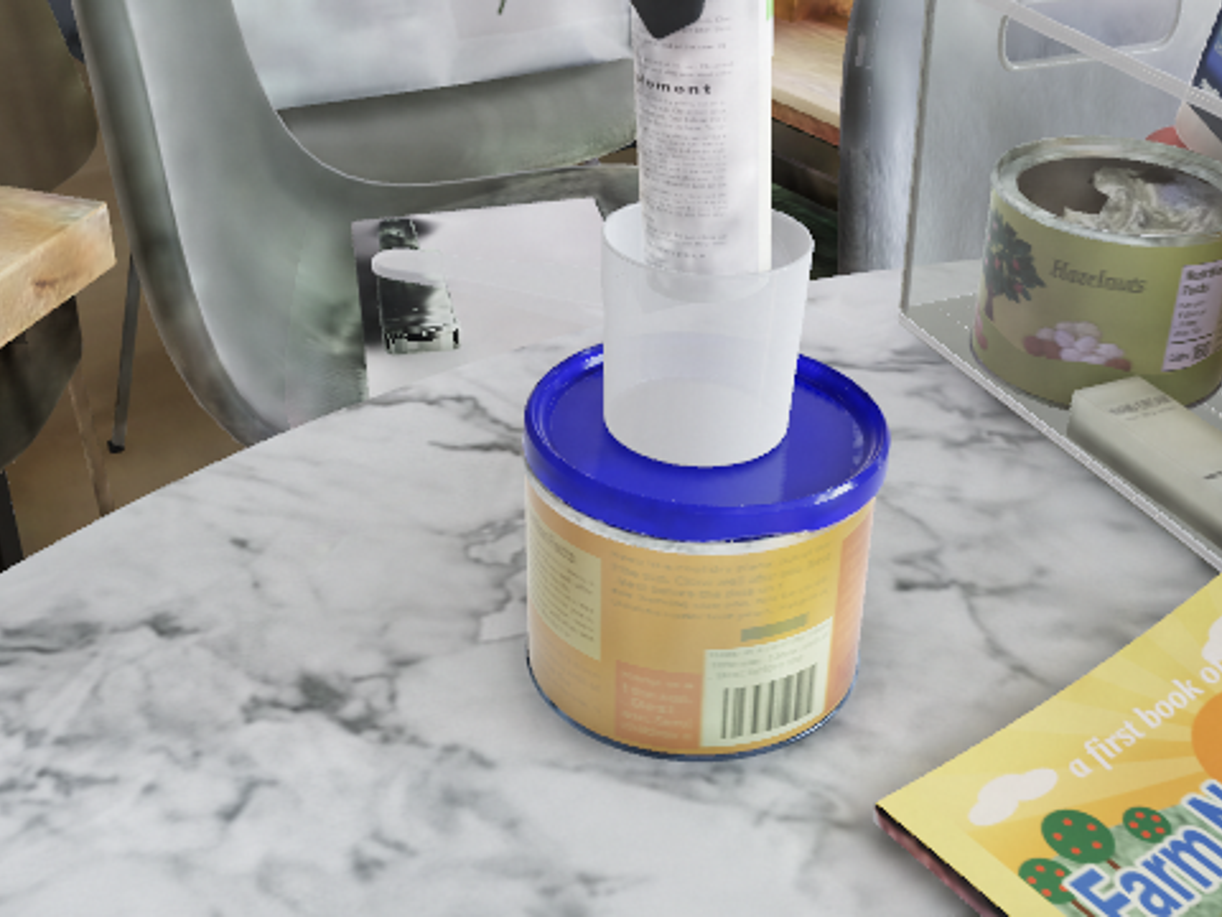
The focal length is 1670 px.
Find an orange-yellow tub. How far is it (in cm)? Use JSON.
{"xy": [673, 622], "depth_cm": 37.4}
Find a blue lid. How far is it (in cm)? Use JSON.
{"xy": [821, 449], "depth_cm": 39.1}
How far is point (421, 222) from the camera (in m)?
1.326
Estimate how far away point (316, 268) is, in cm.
128.2
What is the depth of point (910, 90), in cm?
91.2
